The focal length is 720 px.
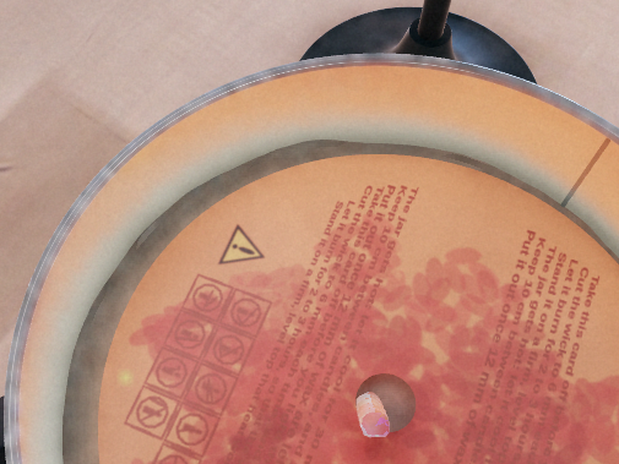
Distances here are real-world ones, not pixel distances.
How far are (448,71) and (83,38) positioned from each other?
15.6 centimetres

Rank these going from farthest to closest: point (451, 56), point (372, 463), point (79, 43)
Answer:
point (79, 43)
point (451, 56)
point (372, 463)

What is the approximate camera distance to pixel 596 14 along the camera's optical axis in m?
0.22

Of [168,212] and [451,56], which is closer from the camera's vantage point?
[168,212]

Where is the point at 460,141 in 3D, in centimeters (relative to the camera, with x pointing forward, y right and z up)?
(9.9, 2.0, 1.2)

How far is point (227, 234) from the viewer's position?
3.69 inches

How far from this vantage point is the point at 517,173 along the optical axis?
99mm

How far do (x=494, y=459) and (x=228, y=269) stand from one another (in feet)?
0.13

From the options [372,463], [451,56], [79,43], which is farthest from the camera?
[79,43]

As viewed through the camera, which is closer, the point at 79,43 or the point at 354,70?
the point at 354,70

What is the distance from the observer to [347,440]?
0.269 ft

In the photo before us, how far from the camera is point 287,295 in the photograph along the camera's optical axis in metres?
0.09

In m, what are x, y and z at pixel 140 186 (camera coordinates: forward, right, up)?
(0.088, -0.021, 0.006)

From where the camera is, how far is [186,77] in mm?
206

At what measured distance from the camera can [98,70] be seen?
0.21 metres

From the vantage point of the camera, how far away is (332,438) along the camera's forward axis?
0.269 feet

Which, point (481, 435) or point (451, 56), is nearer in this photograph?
point (481, 435)

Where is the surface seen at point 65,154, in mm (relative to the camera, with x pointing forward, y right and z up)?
(194, -67, 21)

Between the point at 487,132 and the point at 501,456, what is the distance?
0.132 feet

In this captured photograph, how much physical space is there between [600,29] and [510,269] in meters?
0.15

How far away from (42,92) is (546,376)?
0.17 metres

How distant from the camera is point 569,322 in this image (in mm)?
89
